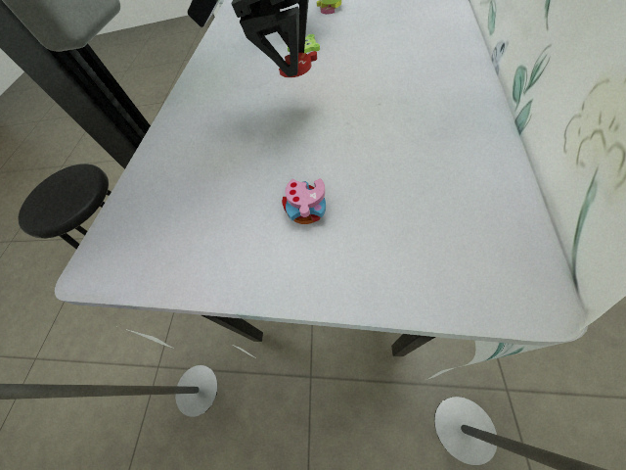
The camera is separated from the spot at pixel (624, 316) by 91.3 centimeters.
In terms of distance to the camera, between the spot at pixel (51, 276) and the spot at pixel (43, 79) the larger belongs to the spot at pixel (51, 276).
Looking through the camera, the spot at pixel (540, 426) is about 79.5 centimeters away.
